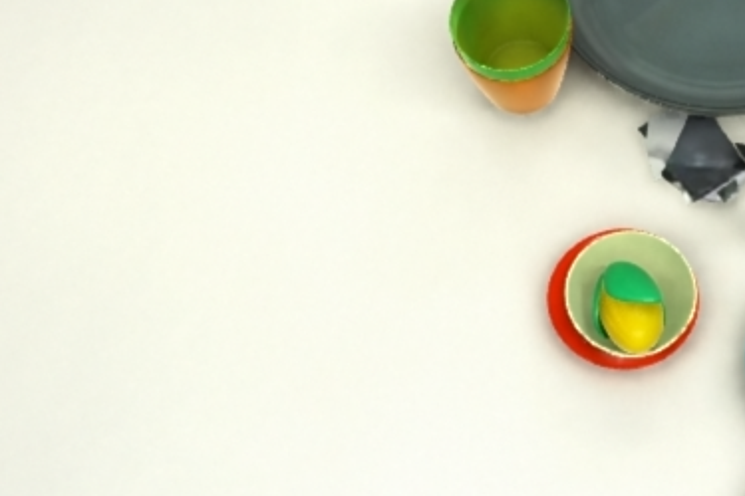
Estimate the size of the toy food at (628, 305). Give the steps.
Actual size: about 5.0 cm
Edges: (594, 289), (665, 324)
Apparent size = sqrt((665 - 594)^2 + (324 - 289)^2) = 79 px
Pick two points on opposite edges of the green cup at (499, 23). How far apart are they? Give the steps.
Actual size: about 7.9 cm
Edges: (449, 23), (569, 23)
Apparent size = 569 - 449 = 120 px
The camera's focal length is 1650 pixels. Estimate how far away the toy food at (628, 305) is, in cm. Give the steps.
Depth = focal length * actual size / apparent size = 1650 * 5.0 / 79 = 104.4 cm
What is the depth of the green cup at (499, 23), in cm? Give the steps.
Depth = focal length * actual size / apparent size = 1650 * 7.9 / 120 = 108.6 cm
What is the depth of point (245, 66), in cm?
118.2
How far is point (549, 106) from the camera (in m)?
1.132
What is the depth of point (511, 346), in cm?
106.2
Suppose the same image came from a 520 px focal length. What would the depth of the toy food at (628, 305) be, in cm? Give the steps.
Depth = focal length * actual size / apparent size = 520 * 5.0 / 79 = 32.9 cm
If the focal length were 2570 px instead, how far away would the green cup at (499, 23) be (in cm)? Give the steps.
Depth = focal length * actual size / apparent size = 2570 * 7.9 / 120 = 169.2 cm
